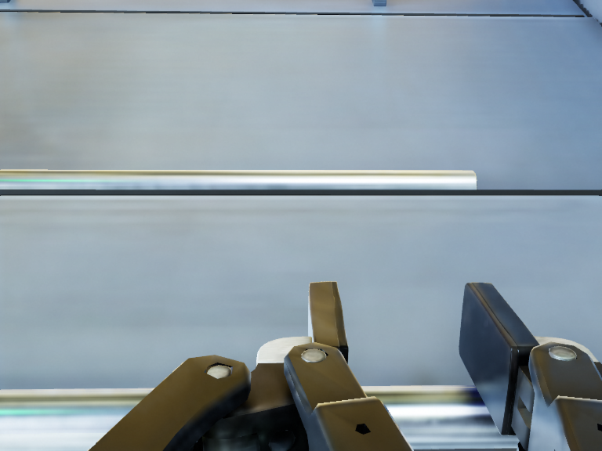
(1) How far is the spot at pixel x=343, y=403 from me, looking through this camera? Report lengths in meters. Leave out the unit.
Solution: 0.102
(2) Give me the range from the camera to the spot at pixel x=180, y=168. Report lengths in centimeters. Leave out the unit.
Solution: 36.5
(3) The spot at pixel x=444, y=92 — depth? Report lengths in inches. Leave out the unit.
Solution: 17.3
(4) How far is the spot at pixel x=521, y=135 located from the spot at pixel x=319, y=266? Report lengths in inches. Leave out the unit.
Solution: 8.5
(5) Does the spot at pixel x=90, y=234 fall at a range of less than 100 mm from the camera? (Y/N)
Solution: N
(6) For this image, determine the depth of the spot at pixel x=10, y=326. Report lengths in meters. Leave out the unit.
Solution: 0.217
